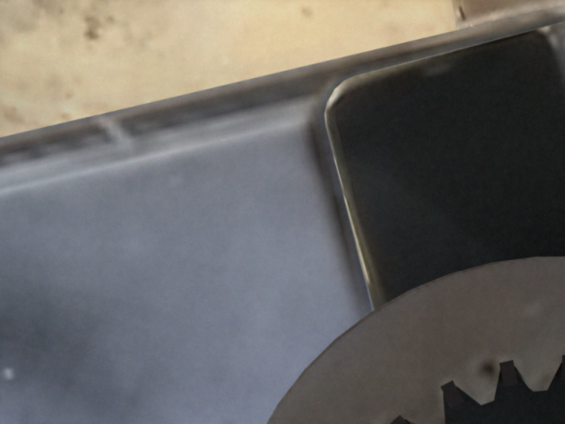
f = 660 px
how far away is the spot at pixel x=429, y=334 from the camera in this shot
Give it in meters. Approx. 0.093 m
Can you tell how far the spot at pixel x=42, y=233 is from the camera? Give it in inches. Approx. 7.8 in
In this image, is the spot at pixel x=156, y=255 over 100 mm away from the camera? Yes
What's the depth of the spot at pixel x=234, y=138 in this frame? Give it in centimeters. Approx. 19.7 cm
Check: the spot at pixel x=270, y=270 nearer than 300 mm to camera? Yes
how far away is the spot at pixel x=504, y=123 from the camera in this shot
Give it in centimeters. Approx. 18.8 cm
